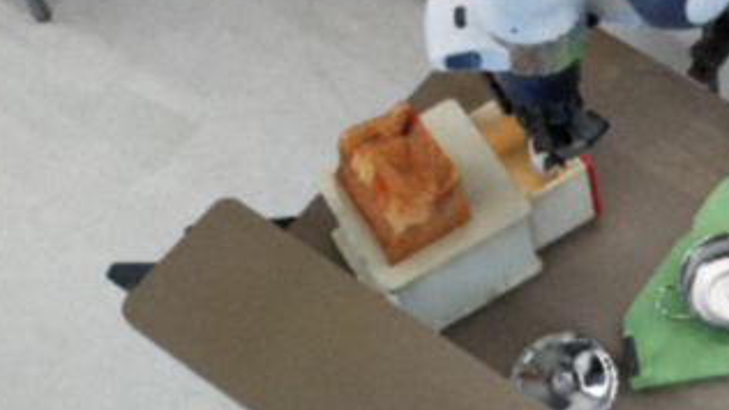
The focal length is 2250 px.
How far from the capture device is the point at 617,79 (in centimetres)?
219.2

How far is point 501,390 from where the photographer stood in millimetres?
1898

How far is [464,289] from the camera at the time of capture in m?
2.060

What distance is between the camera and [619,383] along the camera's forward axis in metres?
2.023

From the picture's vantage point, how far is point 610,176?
2.137 meters

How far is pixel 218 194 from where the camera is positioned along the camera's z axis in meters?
3.072

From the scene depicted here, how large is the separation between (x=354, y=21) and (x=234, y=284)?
1.234 m

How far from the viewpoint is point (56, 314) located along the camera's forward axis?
9.903ft

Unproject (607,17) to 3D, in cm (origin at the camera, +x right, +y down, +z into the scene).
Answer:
(20.0, -15.5, 184.3)

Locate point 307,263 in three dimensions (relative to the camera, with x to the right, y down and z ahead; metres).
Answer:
(-0.049, 0.052, 1.996)

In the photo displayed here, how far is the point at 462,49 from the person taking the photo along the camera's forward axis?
71.10 inches
